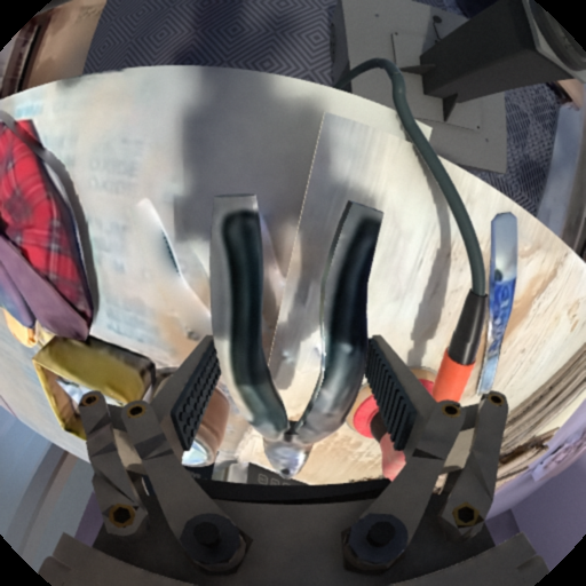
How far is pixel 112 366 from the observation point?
21.8 centimetres

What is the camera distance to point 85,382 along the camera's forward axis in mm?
186

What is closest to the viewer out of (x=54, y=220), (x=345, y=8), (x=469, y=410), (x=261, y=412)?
(x=469, y=410)

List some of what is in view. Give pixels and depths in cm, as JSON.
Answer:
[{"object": "dark hose", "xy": [436, 171], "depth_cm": 14.1}, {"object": "wooden strips", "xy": [538, 403], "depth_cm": 27.7}, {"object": "purple sheets", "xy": [55, 322], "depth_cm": 19.6}, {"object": "blue scraper", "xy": [503, 250], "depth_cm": 17.8}, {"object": "green handled pliers", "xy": [347, 335], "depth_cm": 10.6}]

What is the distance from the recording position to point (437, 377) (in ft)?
0.56

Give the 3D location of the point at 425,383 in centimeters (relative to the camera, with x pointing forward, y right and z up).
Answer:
(23.6, 13.7, -9.4)

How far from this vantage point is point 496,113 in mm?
464

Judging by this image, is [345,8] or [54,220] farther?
[345,8]

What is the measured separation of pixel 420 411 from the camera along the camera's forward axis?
0.07m

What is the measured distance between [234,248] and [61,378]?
0.32 metres

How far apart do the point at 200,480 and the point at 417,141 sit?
0.20 m

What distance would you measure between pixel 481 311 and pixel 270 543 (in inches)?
6.69

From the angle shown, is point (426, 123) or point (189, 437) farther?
point (426, 123)

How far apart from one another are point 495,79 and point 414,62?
0.25 m

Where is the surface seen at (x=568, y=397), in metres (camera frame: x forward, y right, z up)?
(0.266, 0.521, -0.198)

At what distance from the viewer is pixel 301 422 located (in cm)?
14.0

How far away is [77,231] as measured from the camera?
16.4 cm

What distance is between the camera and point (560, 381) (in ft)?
0.87
